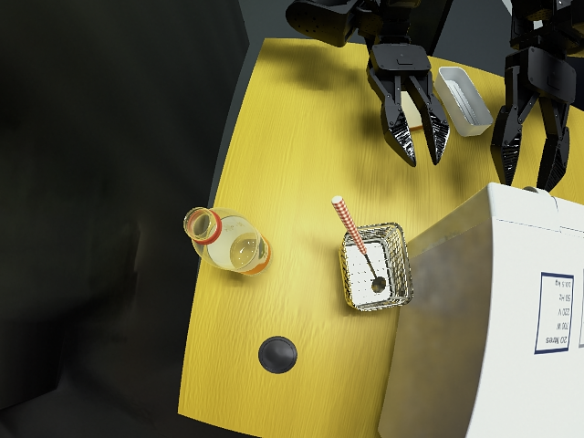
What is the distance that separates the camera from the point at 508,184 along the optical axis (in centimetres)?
26.0

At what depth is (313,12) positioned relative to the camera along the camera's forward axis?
0.345 meters

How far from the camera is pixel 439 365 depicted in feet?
0.706

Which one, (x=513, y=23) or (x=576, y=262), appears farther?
(x=513, y=23)

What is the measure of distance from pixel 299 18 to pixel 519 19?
32.4 centimetres

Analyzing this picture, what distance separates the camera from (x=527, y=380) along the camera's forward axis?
13.8cm

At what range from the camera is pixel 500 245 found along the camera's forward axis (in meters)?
0.170

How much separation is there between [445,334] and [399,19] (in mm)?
383

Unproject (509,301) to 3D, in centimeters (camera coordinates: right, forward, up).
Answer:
(15.7, 15.8, -5.9)

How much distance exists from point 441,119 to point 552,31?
18.8cm

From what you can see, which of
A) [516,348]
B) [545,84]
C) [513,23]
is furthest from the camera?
[513,23]

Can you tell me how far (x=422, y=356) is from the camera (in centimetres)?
26.1

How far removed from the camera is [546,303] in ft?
0.502

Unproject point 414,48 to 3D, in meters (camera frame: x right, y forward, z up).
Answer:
(0.169, 0.321, 0.235)

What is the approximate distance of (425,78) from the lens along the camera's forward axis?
33.7cm

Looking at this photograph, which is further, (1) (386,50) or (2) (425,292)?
(1) (386,50)

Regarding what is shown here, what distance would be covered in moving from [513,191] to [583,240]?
0.319 ft

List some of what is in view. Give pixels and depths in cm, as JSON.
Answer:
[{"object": "clear bottle", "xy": [211, 232], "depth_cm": 22.7}, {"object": "white tray", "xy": [472, 114], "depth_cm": 47.9}, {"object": "checkered utensil", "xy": [355, 234], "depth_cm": 32.3}, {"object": "steel wire basket", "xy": [356, 294], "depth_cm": 40.3}]
